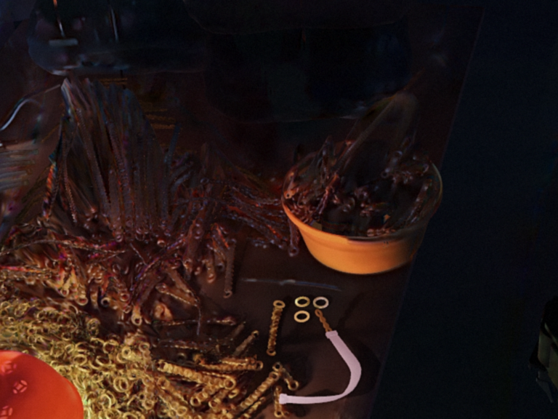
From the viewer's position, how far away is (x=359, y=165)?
2641 mm

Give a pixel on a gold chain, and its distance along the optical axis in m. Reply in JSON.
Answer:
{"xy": [259, 388], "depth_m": 2.348}

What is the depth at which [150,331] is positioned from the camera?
8.094 feet

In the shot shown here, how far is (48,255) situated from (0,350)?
521 mm

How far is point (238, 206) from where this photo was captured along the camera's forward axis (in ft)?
8.613

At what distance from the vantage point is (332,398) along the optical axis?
2314 millimetres

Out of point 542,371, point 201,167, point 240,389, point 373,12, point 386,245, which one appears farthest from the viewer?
point 373,12

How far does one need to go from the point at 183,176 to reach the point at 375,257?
15.89 inches

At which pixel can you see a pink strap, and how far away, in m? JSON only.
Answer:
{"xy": [354, 376], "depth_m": 2.355}

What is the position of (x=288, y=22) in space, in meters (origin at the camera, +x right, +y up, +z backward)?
(0.021, 0.398, -2.861)

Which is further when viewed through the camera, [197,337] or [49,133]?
[49,133]

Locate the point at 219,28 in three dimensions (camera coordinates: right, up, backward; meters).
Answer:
(-0.130, 0.391, -2.909)

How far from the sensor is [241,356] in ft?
7.872

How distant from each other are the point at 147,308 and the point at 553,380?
2.939ft

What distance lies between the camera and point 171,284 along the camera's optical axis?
2.594 metres

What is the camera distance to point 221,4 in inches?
111.93

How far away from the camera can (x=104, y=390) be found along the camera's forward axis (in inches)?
89.81

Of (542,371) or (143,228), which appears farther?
(143,228)

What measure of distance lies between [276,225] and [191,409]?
50.8cm
